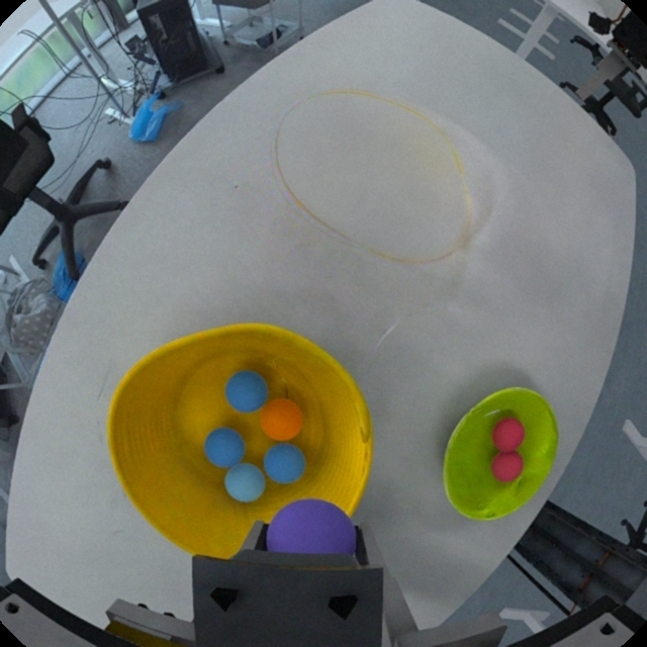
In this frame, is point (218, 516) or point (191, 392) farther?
point (191, 392)

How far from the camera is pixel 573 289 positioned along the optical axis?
0.325 metres

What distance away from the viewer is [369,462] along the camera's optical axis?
0.194m

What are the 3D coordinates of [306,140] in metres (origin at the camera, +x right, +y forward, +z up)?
(-0.020, 0.324, 0.225)

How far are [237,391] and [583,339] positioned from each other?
45.3 cm

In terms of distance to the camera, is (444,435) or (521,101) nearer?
(444,435)

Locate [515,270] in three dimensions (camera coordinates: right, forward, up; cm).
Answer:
(23.9, 32.2, 6.6)

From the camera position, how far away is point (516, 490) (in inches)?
10.57

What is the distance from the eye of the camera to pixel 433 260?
1.040 feet

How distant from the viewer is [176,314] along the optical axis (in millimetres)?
300

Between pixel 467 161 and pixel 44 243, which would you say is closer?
pixel 467 161

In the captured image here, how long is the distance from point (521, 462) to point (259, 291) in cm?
34.4

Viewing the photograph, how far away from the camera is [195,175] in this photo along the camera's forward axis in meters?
0.315

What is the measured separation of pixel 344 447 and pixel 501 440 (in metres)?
0.178

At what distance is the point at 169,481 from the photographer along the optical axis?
23.5 cm

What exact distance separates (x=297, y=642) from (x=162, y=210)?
15.18 inches

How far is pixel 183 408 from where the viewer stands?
284 millimetres
